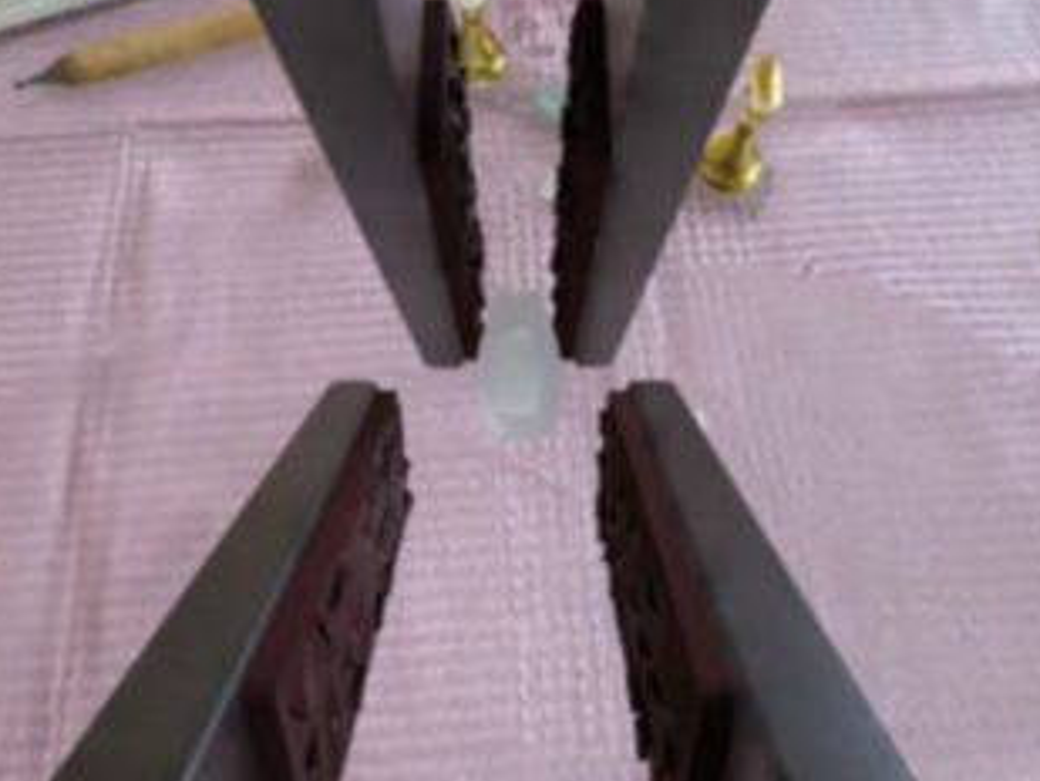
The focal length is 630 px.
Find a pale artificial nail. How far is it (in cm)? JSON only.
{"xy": [509, 304], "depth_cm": 8.4}
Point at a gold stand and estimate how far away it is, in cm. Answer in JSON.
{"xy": [489, 65], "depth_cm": 14.6}
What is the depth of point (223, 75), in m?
0.155
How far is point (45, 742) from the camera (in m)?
0.113
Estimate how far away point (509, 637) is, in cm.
11.9
